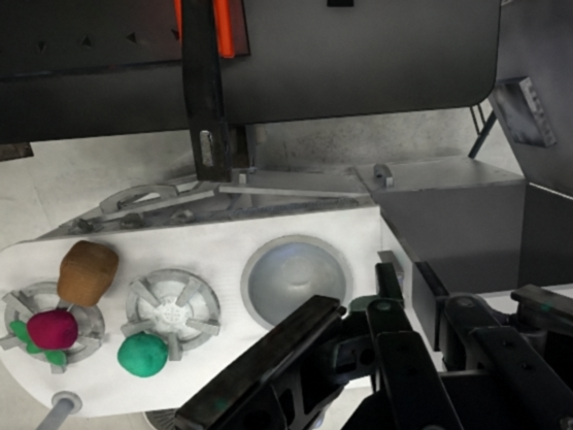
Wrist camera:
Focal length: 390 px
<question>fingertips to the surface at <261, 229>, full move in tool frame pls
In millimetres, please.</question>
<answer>Left: 125 millimetres, then down: 88 millimetres, then forward: 361 millimetres</answer>
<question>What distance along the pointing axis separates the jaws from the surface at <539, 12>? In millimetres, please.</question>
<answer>Approximately 261 millimetres</answer>
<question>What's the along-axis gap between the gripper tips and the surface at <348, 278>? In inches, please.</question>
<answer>Approximately 14 inches</answer>
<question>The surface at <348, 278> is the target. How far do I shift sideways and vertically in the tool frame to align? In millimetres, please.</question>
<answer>Left: 3 millimetres, then down: 165 millimetres</answer>
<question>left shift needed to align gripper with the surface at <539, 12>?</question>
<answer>No</answer>
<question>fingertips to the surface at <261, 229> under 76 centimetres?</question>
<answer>Yes</answer>
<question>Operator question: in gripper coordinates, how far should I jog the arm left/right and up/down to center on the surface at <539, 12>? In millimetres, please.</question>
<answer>Right: 165 millimetres, then up: 154 millimetres</answer>
